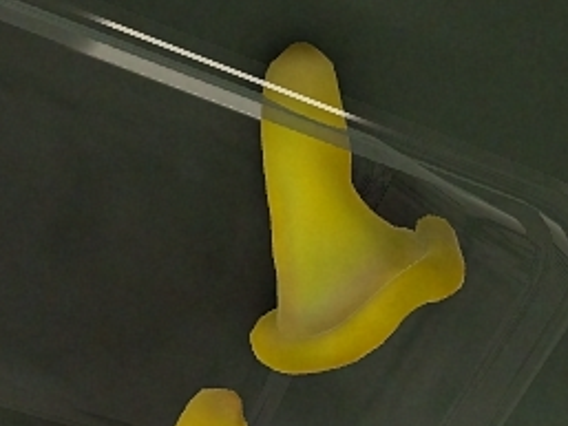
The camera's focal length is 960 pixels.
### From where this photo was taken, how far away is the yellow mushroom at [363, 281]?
18.6 cm

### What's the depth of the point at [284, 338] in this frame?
19.8 cm

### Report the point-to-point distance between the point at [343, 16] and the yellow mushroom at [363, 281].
5.0 cm

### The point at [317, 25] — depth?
18.6 cm

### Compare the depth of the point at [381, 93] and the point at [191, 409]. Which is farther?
The point at [381, 93]

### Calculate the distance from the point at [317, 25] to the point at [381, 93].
2.0 cm

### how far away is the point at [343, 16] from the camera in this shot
18.6 cm

